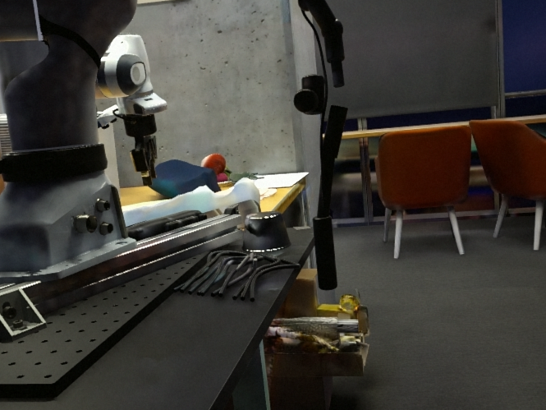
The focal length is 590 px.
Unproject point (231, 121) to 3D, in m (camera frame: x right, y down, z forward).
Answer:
(-0.146, -0.291, 2.040)

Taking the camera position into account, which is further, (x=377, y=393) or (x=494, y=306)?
(x=494, y=306)

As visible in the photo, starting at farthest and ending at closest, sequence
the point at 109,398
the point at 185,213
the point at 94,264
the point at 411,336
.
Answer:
the point at 411,336, the point at 185,213, the point at 94,264, the point at 109,398

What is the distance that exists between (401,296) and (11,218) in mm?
2423

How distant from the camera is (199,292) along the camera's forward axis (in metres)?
0.709

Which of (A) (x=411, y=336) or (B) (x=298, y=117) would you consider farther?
(A) (x=411, y=336)

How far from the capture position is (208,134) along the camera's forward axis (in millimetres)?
2063

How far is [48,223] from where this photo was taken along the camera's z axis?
2.201ft

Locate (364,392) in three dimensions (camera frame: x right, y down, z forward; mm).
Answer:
(310, 631, 1974)

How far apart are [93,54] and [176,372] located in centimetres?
43.6

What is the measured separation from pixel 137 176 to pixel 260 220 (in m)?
1.324

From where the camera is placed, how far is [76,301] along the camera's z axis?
27.08 inches

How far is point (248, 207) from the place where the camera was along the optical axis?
1180 mm

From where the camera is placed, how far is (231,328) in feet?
1.941

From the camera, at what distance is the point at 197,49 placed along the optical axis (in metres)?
2.015

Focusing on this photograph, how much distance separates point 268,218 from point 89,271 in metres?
0.304

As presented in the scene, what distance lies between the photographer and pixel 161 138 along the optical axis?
209.5 centimetres
